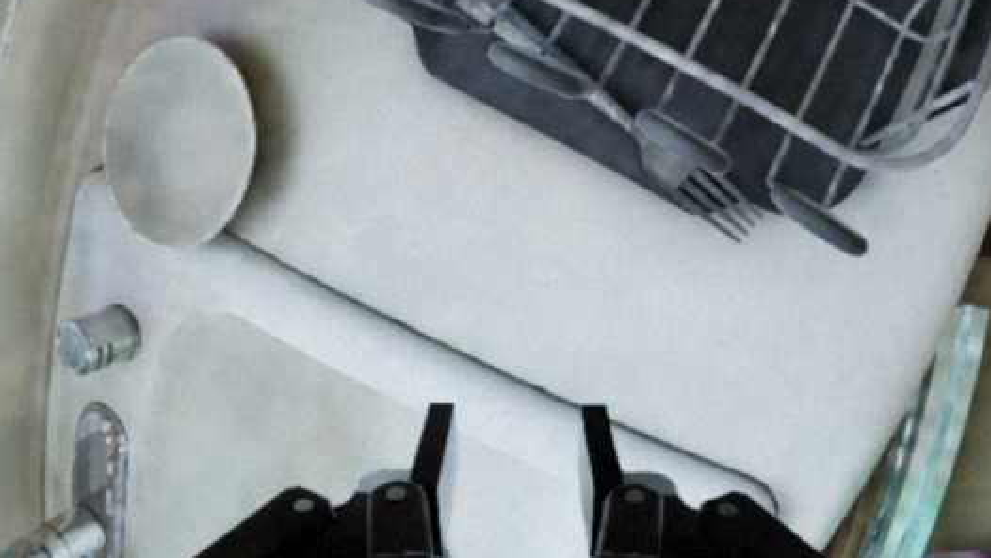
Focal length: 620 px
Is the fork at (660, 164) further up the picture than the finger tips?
Yes.
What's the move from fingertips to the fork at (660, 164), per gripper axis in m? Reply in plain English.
Go 0.071 m right, 0.051 m up and 0.168 m forward.
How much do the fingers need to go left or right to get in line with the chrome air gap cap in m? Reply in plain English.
I'd say 0.292 m left.
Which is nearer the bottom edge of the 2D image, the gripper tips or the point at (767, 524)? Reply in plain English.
The point at (767, 524) is closer to the bottom edge than the gripper tips.
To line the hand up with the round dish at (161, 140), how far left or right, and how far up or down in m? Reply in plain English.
I'd say 0.256 m left and 0.062 m up.
